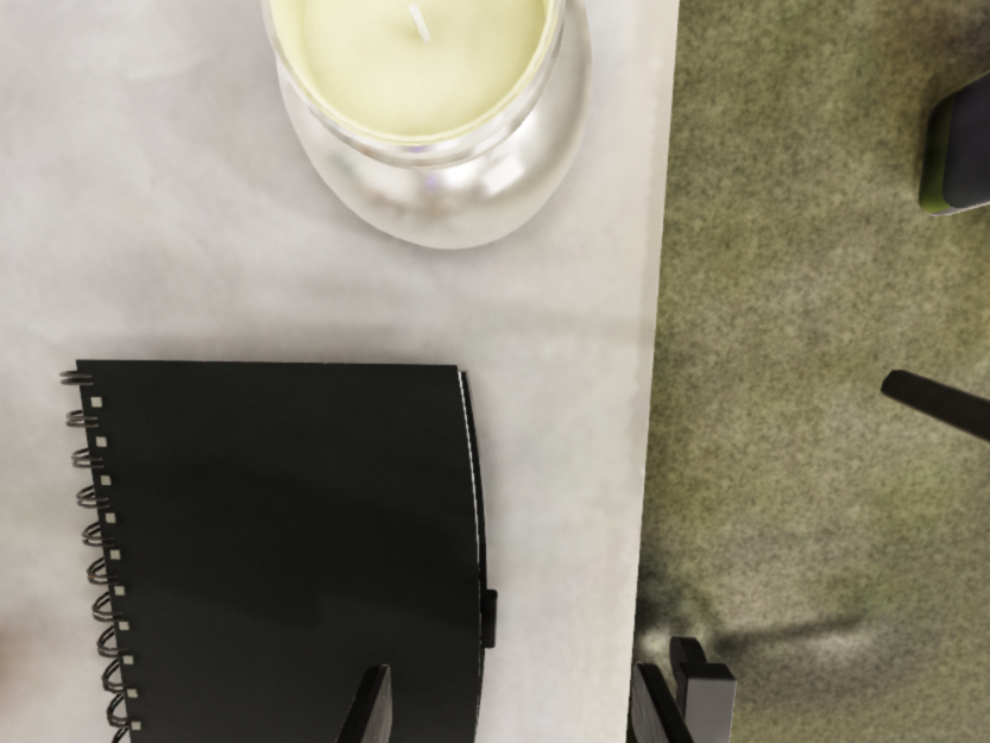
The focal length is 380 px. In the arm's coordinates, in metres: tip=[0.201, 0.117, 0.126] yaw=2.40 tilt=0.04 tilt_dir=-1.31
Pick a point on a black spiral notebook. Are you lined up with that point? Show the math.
Black spiral notebook: pixel (227, 680)
Going straight down, the gripper lands at: (512, 586)
Error right in the image ≈ -0.107 m
Error up in the image ≈ -0.024 m
Image right, in the arm's axes = (cos(yaw), sin(yaw)) = (cos(2.40), sin(2.40)) = (-0.737, 0.675)
Image up, in the arm's axes = (-sin(yaw), cos(yaw)) = (-0.675, -0.737)
Move = error right × image right + error up × image up = -0.107 × (-0.737, 0.675) + (-0.024) × (-0.675, -0.737) = (0.095, -0.055) m
Target = tip + move = (0.201, 0.117) + (0.095, -0.055) = (0.296, 0.062) m
Length of the move = √(0.095² + (-0.055)²) = 0.110 m
Lined up (within 0.02 m)? 0.110 ≥ 0.02, so no
